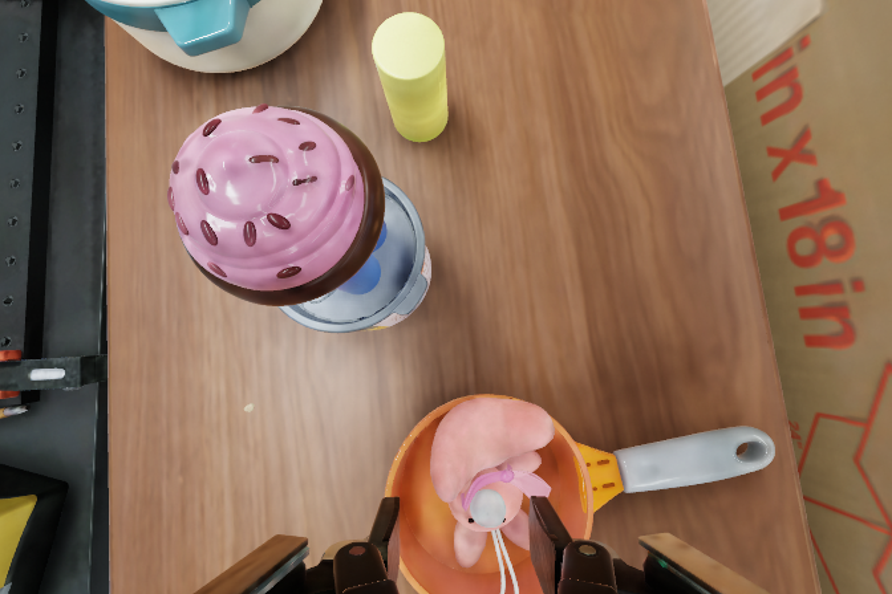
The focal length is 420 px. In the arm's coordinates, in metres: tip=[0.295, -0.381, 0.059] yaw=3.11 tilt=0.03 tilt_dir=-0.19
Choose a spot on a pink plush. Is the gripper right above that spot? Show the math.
Pink plush: at (489, 432)
Going straight down, the gripper lands at: (464, 501)
Error right in the picture ≈ 0.010 m
Error up in the picture ≈ 0.030 m
Picture right, in the arm's axes = (cos(yaw), sin(yaw)) = (cos(3.11), sin(3.11)) = (-1.000, 0.032)
Picture up, in the arm's axes = (-sin(yaw), cos(yaw)) = (-0.032, -1.000)
Move = error right × picture right + error up × picture up = 0.010 × (-1.000, 0.032) + 0.030 × (-0.032, -1.000) = (-0.011, -0.030) m
Goal = tip + move = (0.295, -0.381) + (-0.011, -0.030) = (0.284, -0.411) m
Distance to move = √((-0.011)² + (-0.030)²) = 0.032 m
Lined up (within 0.02 m)? 0.032 ≥ 0.02, so no
